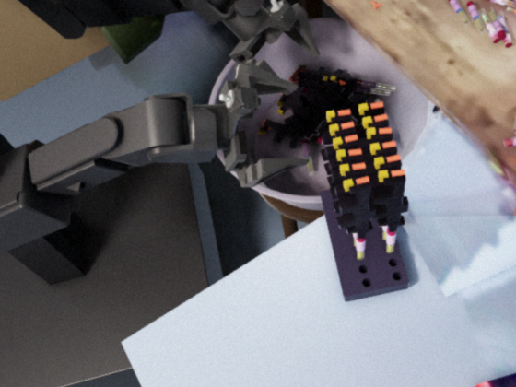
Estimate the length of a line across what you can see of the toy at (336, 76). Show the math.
True size ≈ 17.0 cm
Edges: (297, 68), (396, 88)
Size in the image = √((396 − 297)² + (88 − 68)²) = 101 px
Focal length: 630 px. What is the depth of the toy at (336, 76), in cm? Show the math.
Depth = focal length × true size / size in the image = 630 × 17.0 / 101 = 106.0 cm
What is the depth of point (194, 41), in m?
2.005
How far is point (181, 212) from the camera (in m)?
1.419
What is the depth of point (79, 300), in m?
1.347
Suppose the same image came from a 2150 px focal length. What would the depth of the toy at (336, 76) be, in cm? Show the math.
Depth = focal length × true size / size in the image = 2150 × 17.0 / 101 = 361.9 cm
